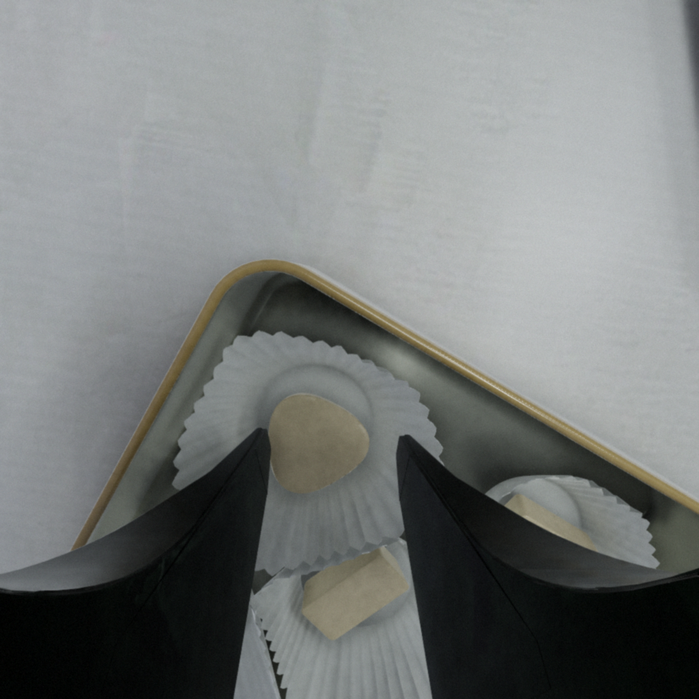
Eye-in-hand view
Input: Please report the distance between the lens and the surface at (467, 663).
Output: roughly 0.078 meters
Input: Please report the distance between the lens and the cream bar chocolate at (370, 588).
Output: roughly 0.170 meters
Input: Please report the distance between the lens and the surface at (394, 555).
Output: roughly 0.186 meters
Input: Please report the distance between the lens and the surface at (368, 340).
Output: roughly 0.175 meters
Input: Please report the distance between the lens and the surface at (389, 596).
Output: roughly 0.172 meters
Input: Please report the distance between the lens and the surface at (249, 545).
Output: roughly 0.117 meters
